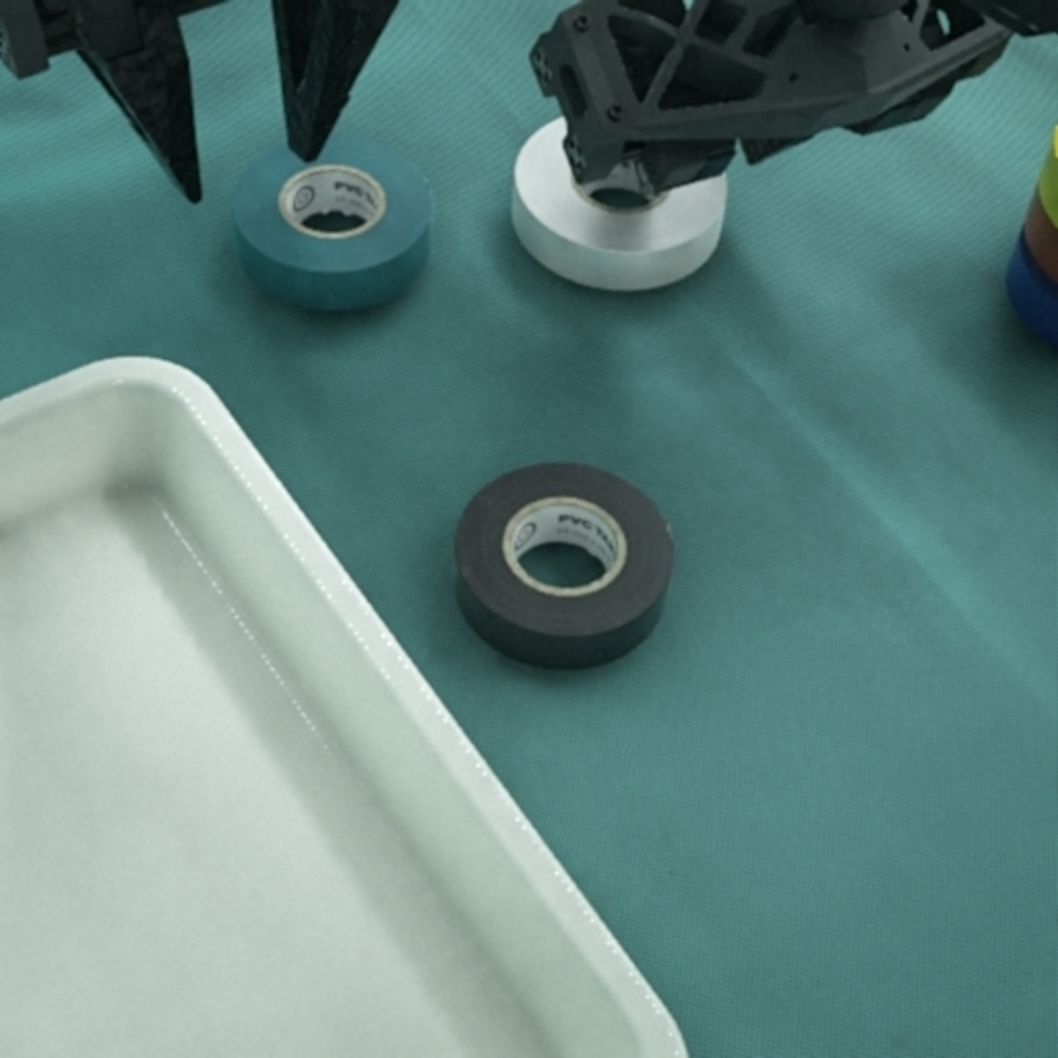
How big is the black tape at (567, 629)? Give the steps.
Real size ≈ 6.6 cm
Opposite edges: (453, 567), (673, 567)
Size in pixels = 673 − 453 = 220 px
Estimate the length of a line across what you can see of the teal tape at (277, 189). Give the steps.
Real size ≈ 6.8 cm
Opposite edges: (234, 223), (431, 223)
Size in pixels = 431 − 234 = 197 px
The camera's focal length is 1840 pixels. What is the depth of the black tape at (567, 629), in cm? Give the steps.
Distance from the camera = focal length × real size ÷ size in pixels = 1840 × 6.6 ÷ 220 = 55.2 cm
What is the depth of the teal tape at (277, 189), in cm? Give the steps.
Distance from the camera = focal length × real size ÷ size in pixels = 1840 × 6.8 ÷ 197 = 63.5 cm
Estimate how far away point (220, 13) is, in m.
0.739
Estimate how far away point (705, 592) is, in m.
0.578
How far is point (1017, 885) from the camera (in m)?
0.521
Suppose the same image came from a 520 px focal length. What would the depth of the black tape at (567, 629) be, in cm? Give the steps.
Distance from the camera = focal length × real size ÷ size in pixels = 520 × 6.6 ÷ 220 = 15.6 cm
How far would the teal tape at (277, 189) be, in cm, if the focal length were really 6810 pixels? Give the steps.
Distance from the camera = focal length × real size ÷ size in pixels = 6810 × 6.8 ÷ 197 = 235.1 cm
